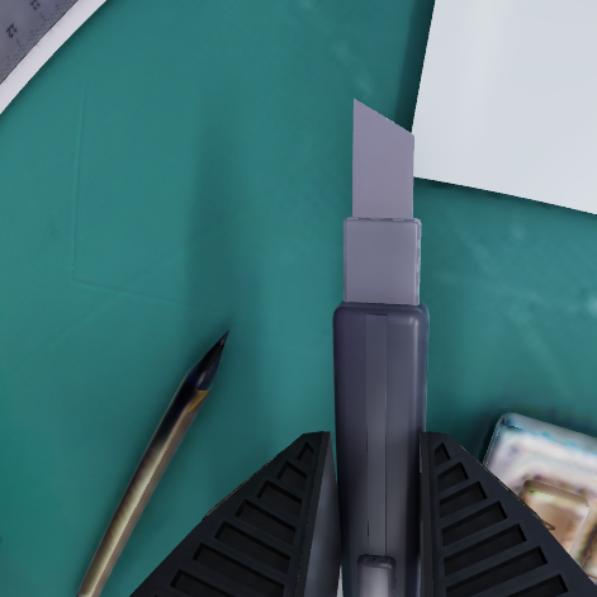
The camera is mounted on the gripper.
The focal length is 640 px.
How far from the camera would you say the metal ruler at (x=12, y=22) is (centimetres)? 15.3 cm, roughly.
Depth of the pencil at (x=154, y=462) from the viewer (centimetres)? About 17.2 cm.
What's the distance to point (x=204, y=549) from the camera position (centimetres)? The camera is 8.4 cm from point (x=204, y=549).
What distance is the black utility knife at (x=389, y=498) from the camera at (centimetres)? It's roughly 10.2 cm from the lens.
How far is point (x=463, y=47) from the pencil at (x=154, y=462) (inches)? Just about 5.1 in.
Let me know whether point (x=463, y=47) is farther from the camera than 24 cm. No
